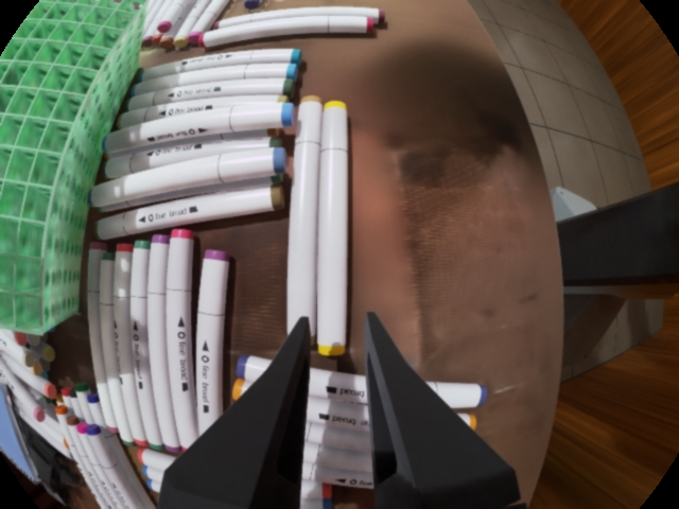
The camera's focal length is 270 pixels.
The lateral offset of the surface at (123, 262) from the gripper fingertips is 14 cm to the left.
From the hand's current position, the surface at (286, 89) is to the left.
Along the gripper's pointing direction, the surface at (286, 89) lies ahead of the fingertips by 12 cm.
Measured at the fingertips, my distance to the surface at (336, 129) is 11 cm.
